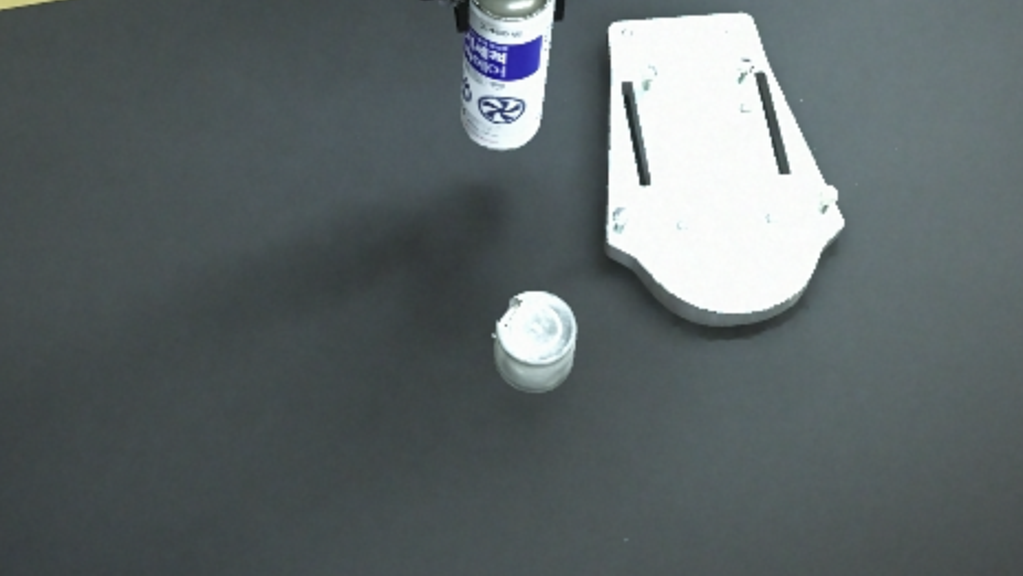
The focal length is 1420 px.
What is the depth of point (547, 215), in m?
1.13
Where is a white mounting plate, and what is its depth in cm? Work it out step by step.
Pixel: (735, 201)
Edges: (606, 169), (819, 169)
Apparent size = 819 - 606 = 213 px
Actual size ~ 16.9 cm
Distance = focal length * actual size / apparent size = 1420 * 16.9 / 213 = 112.7 cm
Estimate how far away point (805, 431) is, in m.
1.03
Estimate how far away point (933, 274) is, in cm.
110.5
